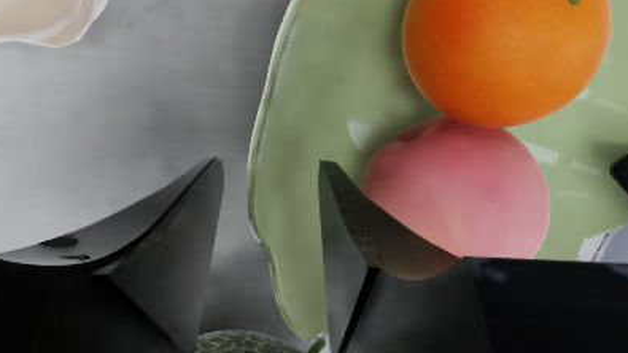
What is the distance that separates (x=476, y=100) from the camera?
0.166m

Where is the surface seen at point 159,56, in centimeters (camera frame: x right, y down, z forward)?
(-5.9, -4.6, 16.4)

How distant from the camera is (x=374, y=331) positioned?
7.4cm

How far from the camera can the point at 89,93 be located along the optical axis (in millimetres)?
158

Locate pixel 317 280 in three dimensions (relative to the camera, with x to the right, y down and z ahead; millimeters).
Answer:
(1, 44, 196)

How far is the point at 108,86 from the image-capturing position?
6.30 inches

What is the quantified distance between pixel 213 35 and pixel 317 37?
4.1 cm

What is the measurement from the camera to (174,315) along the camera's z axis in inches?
3.97

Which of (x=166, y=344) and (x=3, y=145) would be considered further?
(x=3, y=145)

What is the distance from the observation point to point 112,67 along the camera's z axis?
0.517 ft

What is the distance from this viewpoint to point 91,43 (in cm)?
15.1

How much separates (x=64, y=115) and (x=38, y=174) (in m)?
0.025

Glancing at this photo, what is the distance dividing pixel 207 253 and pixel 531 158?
0.135 m

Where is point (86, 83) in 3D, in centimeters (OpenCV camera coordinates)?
(-8.3, -3.4, 15.6)

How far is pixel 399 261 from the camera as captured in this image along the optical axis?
0.073m

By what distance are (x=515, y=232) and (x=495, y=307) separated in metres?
0.155

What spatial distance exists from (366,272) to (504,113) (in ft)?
0.404

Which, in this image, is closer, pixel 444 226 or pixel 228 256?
pixel 444 226

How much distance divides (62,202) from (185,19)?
0.285ft

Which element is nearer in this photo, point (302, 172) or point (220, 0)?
point (220, 0)

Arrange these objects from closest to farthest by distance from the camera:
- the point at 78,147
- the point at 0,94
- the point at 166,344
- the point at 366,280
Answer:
the point at 366,280 → the point at 166,344 → the point at 0,94 → the point at 78,147

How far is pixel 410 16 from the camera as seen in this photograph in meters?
0.173

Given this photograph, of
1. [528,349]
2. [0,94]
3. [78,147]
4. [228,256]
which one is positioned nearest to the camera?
[528,349]
